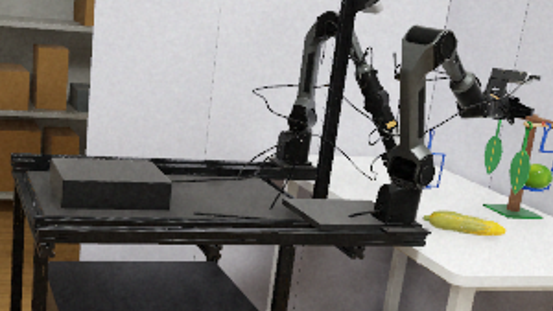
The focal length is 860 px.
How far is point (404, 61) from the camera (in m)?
1.843
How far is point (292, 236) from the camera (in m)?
1.886
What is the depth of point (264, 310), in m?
3.147
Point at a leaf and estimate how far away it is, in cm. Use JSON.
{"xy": [520, 159], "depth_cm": 225.1}
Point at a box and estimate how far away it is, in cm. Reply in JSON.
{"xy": [80, 183], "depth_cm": 197.7}
